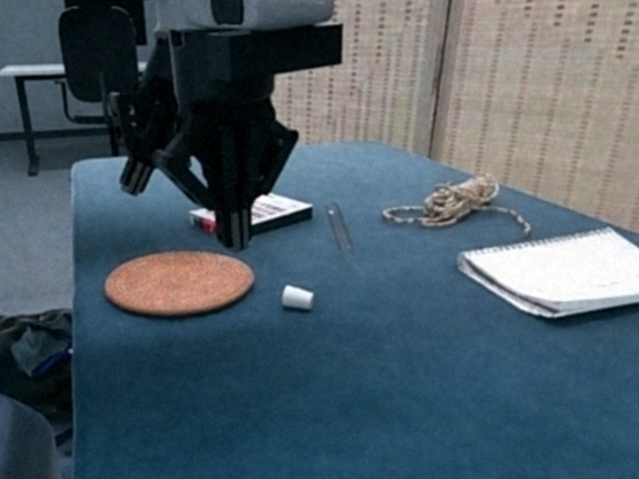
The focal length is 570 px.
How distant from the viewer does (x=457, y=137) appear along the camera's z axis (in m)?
1.410

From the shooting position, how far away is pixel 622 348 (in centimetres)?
50.6

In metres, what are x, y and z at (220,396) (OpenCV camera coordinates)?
(-0.074, 0.117, 0.406)

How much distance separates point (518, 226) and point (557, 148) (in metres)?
0.579

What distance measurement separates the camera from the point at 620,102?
1.243 meters

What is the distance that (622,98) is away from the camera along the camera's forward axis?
123.9 centimetres

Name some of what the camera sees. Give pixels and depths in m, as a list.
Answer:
- brown round woven trivet (223,275): 0.603 m
- white spiral notebook (582,269): 0.647 m

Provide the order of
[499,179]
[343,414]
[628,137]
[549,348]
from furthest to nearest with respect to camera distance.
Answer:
1. [499,179]
2. [628,137]
3. [549,348]
4. [343,414]

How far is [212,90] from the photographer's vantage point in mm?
398

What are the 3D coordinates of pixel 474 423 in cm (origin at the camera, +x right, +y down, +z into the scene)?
(10.5, 12.7, 39.5)

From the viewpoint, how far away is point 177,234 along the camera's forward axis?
2.442 ft

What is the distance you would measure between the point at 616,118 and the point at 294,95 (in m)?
0.740

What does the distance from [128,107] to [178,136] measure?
23.4 cm

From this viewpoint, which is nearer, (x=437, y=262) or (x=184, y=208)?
(x=437, y=262)

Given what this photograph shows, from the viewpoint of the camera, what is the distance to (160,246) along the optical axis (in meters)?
0.701

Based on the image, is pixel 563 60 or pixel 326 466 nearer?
pixel 326 466

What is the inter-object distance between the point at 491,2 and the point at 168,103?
912 millimetres

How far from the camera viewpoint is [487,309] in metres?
0.567
